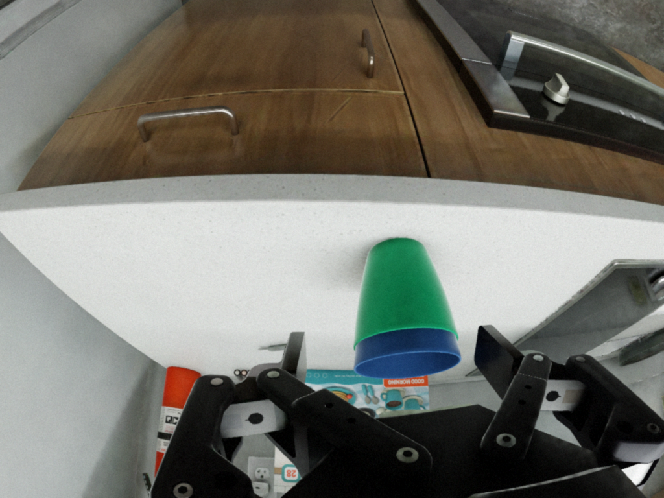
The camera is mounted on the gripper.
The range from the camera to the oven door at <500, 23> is 50.7 centimeters.
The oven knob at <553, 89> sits 32.9 centimeters from the camera.
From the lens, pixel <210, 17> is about 54.2 centimeters away.
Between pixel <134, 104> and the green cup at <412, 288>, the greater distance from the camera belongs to pixel <134, 104>.
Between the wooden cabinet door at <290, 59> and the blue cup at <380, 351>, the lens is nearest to the blue cup.
